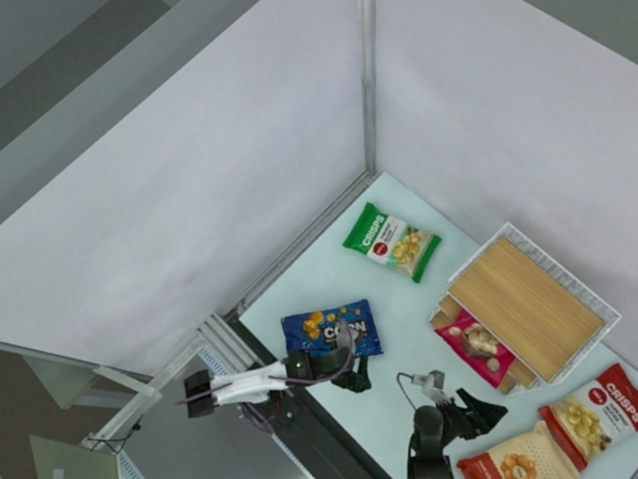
- depth of the red chips bag at column 586, row 438: 1.42 m
- the shelf at column 515, row 298 range from camera: 1.20 m
- the point at column 520, row 275 or the point at column 257, row 416 farther away: The point at column 257, row 416
- the green chips bag at column 395, row 248 behind the point at column 361, row 362 (depth): 0.28 m
- the shelf at column 515, row 298 to the green chips bag at column 395, row 248 straight line: 0.51 m
